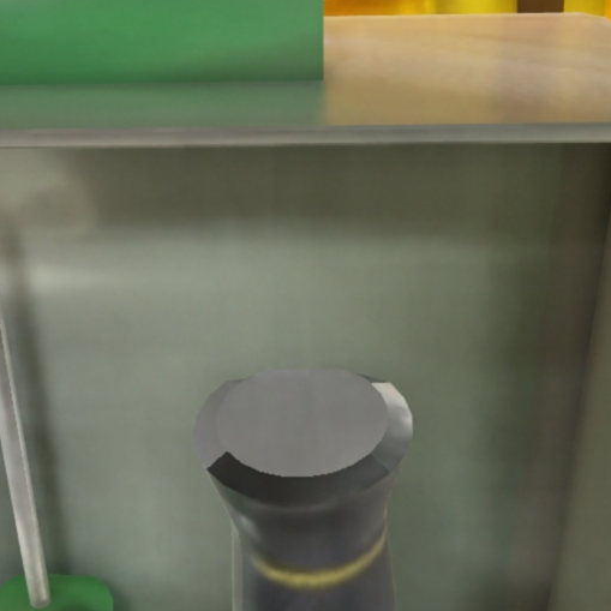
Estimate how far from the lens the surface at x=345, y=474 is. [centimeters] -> Depth: 7.4 cm.
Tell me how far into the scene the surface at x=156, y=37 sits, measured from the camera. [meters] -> Maybe 0.082 m.
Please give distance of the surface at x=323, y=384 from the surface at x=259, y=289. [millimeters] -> roughly 48 mm
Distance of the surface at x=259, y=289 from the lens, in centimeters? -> Roughly 13.0 cm.
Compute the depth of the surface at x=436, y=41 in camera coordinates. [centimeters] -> That's 9.9 cm.
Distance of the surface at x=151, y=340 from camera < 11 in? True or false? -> true
